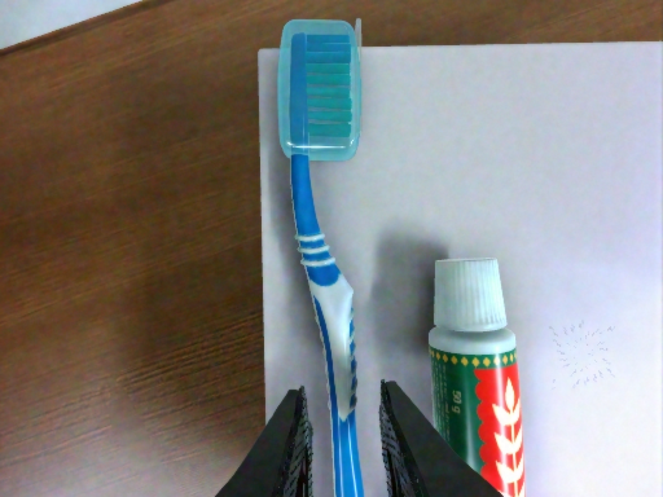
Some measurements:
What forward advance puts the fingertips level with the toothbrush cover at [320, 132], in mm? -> 28
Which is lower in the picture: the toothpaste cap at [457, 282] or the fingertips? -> the fingertips
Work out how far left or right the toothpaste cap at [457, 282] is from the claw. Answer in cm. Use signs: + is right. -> +2.8
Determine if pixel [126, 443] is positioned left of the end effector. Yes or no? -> yes
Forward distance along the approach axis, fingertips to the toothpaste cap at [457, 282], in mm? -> 8
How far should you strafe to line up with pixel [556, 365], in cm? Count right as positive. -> +6.4
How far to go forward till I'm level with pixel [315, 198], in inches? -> 1.4
